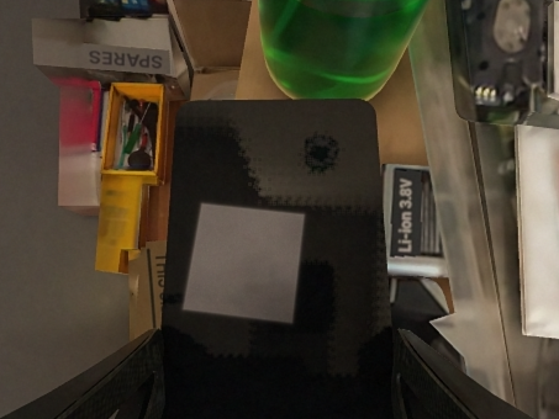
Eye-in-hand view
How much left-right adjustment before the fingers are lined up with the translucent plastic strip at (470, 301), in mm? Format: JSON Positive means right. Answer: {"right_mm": 72}
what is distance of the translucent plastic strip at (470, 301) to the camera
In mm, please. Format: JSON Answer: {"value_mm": 126}
